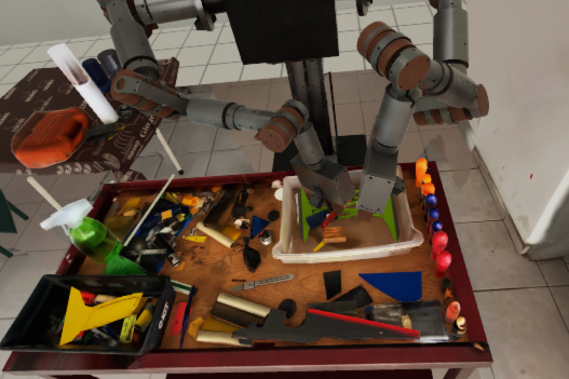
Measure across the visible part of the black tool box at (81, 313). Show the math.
Real span ≈ 32.7 cm
Endpoints: (19, 312), (169, 315)
Span in the image = √((169 − 19)² + (315 − 312)²) = 150 px
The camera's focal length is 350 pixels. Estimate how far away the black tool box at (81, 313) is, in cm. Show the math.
Depth = focal length × real span / span in the image = 350 × 32.7 / 150 = 76.3 cm
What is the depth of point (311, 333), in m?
0.74
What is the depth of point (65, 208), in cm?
81.9
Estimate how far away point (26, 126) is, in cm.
138.2
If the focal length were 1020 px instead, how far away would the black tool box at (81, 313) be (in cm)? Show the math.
Depth = focal length × real span / span in the image = 1020 × 32.7 / 150 = 222.4 cm
